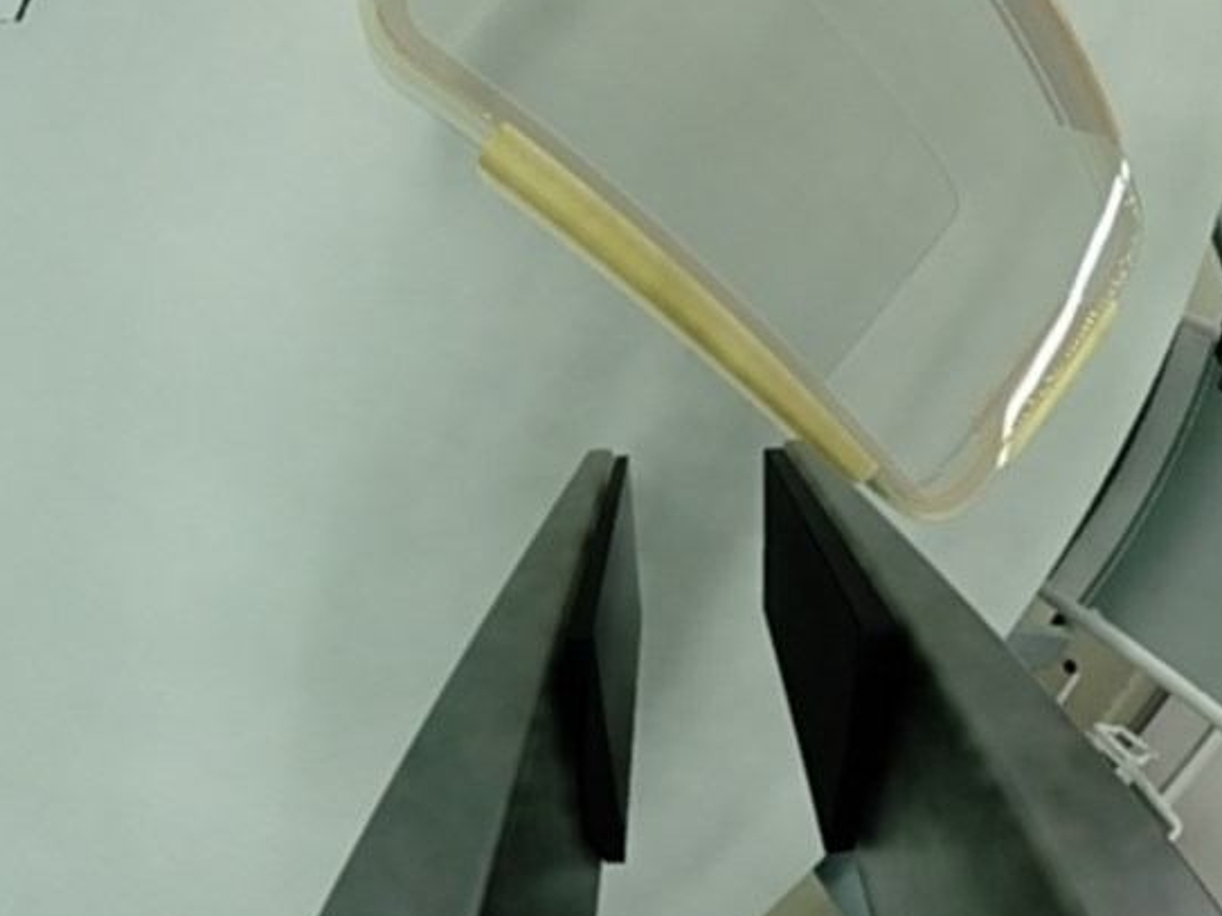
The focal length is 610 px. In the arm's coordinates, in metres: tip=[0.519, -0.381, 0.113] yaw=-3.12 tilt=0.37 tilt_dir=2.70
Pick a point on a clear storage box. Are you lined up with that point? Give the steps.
Clear storage box: pixel (676, 52)
Where the gripper would land: (567, 363)
Error right in the image ≈ 0.012 m
Error up in the image ≈ 0.078 m
Image right, in the arm's axes = (cos(yaw), sin(yaw)) = (cos(-3.12), sin(-3.12)) = (-1.000, -0.022)
Image up, in the arm's axes = (-sin(yaw), cos(yaw)) = (0.022, -1.000)
Move = error right × image right + error up × image up = 0.012 × (-1.000, -0.022) + 0.078 × (0.022, -1.000) = (-0.010, -0.078) m
Target = tip + move = (0.519, -0.381) + (-0.010, -0.078) = (0.509, -0.459) m
Length of the move = √((-0.010)² + (-0.078)²) = 0.079 m
Lined up (within 0.02 m)? 0.079 ≥ 0.02, so no
